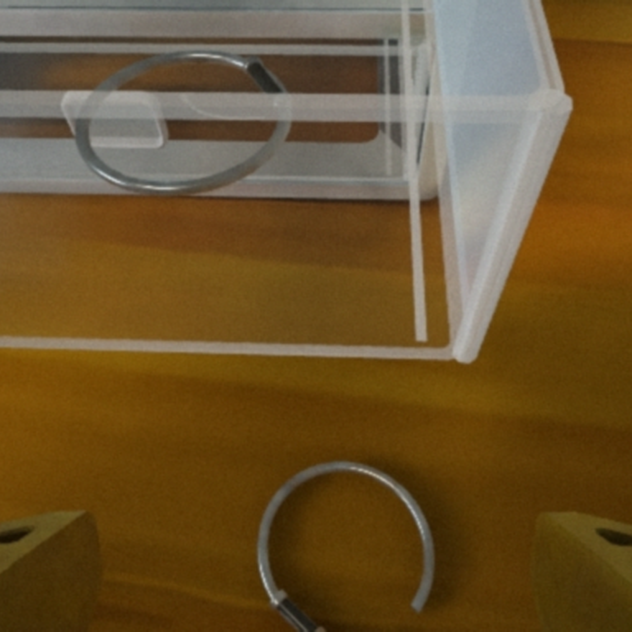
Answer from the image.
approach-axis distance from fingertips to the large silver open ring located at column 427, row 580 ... 5.0 cm
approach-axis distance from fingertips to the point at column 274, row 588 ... 5.0 cm
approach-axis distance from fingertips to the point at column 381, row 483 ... 7.3 cm
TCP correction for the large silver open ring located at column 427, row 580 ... 2.9 cm to the right, 5.8 cm down
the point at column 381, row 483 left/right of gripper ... Right
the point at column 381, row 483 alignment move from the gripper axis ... 1.8 cm to the right, 4.4 cm down
